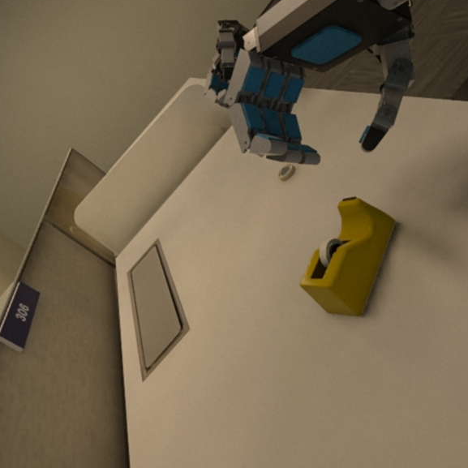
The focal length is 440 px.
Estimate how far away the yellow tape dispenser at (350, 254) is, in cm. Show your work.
Physical size ≈ 15.3 cm
Edges: (325, 311), (372, 206)
Size in pixels = sqrt((372 - 325)^2 + (311 - 206)^2) = 115 px
Distance = focal length * physical size / size in pixels = 440 * 15.3 / 115 = 58.5 cm
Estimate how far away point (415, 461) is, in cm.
39.8
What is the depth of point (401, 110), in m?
0.77
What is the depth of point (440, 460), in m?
0.38
